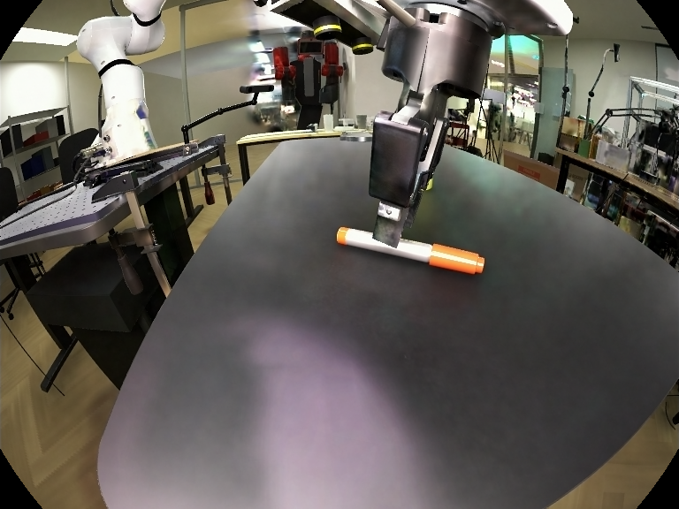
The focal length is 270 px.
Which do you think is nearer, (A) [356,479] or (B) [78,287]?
(A) [356,479]

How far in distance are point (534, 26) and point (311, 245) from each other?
25.9 centimetres

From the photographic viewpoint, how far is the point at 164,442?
0.306 feet

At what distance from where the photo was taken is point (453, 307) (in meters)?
0.181

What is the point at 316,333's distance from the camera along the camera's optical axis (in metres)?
0.166

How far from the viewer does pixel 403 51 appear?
12.9cm

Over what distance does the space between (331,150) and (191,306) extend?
718 millimetres

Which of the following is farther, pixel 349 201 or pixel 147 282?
pixel 147 282

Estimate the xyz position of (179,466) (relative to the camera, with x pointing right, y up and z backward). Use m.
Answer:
(-0.076, -0.101, -0.084)

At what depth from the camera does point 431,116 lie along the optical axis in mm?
142

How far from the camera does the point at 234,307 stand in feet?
0.617

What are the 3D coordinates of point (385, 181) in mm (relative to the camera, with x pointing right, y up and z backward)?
(27, 44, -156)

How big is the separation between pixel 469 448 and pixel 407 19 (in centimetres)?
22.2

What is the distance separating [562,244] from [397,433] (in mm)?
312

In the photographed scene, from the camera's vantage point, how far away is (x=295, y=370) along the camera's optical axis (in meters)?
0.141

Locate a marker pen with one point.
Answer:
(362, 242)

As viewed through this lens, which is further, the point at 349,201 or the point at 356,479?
the point at 349,201

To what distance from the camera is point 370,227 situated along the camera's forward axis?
30.0 cm
